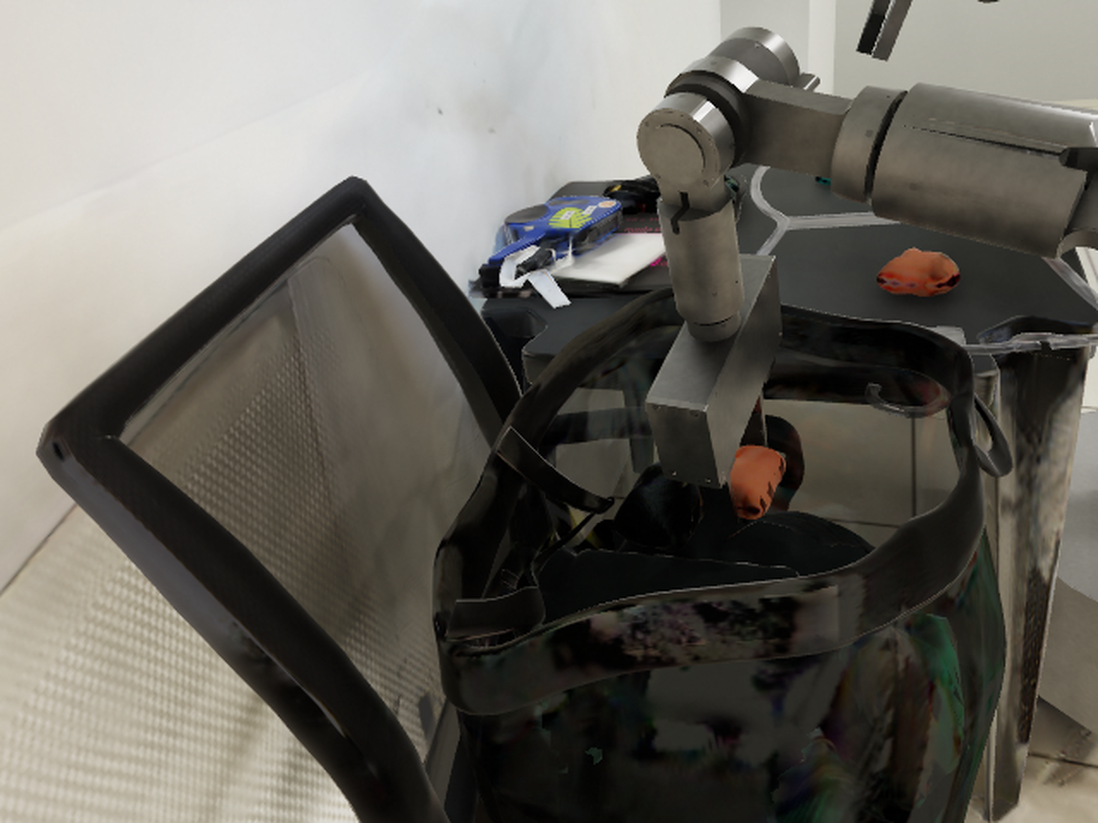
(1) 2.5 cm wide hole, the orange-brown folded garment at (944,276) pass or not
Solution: nope
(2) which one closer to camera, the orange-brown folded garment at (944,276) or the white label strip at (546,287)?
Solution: the orange-brown folded garment
